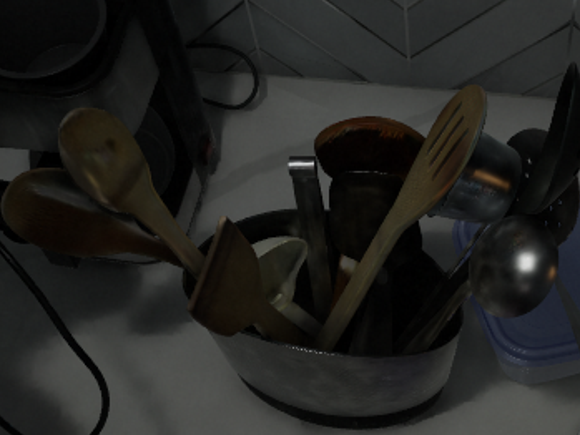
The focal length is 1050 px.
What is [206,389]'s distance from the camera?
89.3 cm

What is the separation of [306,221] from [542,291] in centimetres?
18.2

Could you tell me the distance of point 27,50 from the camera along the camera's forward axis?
2.841 feet

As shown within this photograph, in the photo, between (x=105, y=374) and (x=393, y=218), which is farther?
(x=105, y=374)

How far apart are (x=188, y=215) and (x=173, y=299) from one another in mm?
79

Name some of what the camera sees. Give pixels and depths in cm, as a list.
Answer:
- metal ladle (509, 261): 63.8 cm
- slotted wooden utensil (446, 155): 65.7 cm
- brown wooden spoon (47, 215): 71.1 cm
- silver container (398, 391): 77.6 cm

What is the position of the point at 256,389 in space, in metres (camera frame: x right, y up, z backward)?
(-0.026, -0.137, -0.847)

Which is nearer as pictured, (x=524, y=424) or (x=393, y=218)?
(x=393, y=218)

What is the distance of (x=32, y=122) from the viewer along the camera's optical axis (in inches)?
31.38

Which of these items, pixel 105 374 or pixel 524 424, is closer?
pixel 524 424

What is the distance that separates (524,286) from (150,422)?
38.1 cm

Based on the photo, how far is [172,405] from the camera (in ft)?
2.916

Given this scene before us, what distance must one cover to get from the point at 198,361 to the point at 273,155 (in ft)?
0.727

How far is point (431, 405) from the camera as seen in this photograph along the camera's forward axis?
0.843 meters

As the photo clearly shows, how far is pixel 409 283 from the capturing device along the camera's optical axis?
813 mm

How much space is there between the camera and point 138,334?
931mm

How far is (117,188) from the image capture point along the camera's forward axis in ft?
2.377

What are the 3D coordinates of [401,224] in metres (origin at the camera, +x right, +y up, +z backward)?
(0.074, -0.005, -0.695)
